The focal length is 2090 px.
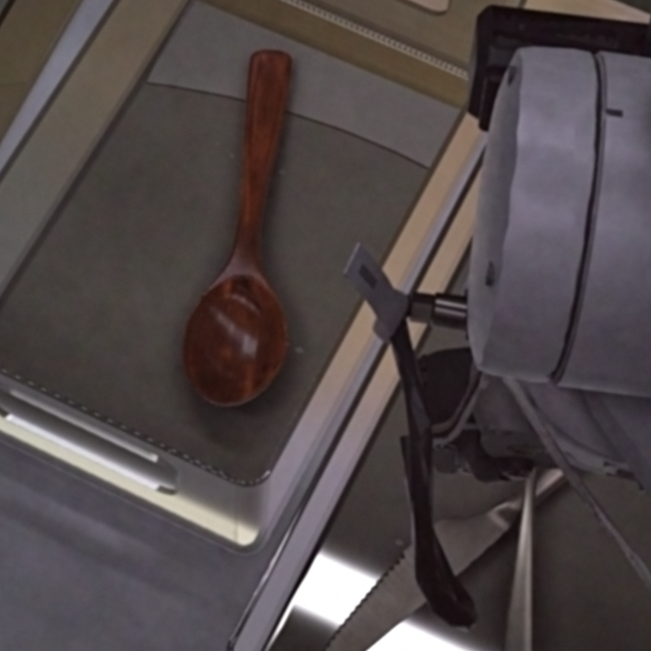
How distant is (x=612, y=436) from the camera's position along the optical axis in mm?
501

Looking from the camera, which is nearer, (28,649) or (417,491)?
(417,491)

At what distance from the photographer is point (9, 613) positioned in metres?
0.826

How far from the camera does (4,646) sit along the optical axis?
81.9 cm

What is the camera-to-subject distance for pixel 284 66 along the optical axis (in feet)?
3.067

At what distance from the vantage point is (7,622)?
0.824 metres

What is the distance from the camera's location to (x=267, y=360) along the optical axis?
0.867 metres

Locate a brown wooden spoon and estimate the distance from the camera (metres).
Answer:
[225, 318], 0.879 metres

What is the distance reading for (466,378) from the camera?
63.1 centimetres

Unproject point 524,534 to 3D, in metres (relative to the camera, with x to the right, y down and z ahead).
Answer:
(0.079, 0.083, 0.832)

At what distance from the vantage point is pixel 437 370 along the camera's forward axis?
2.097 ft

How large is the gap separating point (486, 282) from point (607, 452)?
97 mm

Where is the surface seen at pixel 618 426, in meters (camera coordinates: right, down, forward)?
(0.070, 0.024, 0.496)

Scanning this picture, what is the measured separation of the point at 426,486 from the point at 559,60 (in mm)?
120

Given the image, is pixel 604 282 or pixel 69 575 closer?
pixel 604 282

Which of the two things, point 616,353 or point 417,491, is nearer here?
point 616,353

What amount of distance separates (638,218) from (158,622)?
432 millimetres

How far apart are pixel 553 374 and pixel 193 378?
0.403 meters

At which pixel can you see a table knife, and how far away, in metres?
(382, 611), 0.822 metres
